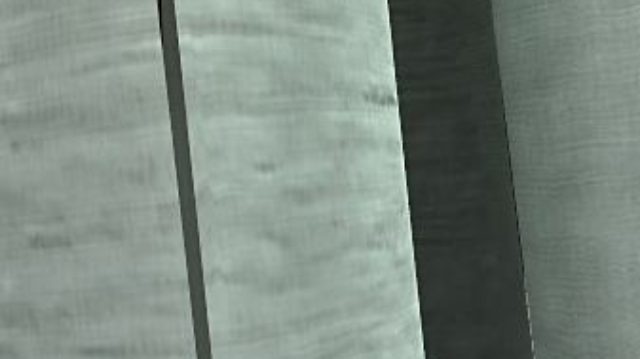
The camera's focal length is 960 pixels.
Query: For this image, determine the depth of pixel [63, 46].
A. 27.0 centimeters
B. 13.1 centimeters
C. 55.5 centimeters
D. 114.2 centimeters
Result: B
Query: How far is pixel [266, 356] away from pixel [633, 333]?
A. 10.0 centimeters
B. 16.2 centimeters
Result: A
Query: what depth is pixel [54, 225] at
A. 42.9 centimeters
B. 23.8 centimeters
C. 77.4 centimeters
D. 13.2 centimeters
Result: D
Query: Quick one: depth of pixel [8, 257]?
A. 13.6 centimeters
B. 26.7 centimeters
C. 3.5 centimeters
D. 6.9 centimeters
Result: A
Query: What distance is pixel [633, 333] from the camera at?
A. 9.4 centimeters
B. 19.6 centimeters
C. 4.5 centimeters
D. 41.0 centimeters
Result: B
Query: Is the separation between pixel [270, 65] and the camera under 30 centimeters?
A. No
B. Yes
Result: B
